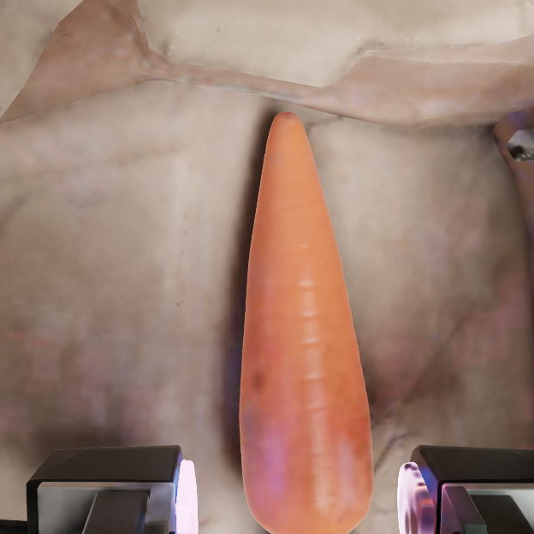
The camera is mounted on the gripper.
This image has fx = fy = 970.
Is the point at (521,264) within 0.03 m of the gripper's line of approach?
no
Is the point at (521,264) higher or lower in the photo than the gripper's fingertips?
higher
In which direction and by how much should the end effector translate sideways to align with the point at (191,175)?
2.3 cm left
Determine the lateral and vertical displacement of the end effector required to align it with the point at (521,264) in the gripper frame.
5.8 cm right / 4.1 cm up
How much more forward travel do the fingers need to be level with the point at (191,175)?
2.0 cm
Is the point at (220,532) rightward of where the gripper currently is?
no
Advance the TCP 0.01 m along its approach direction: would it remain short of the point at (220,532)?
yes
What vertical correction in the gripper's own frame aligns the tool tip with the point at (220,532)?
2.2 cm down
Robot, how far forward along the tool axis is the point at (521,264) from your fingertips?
3.9 cm
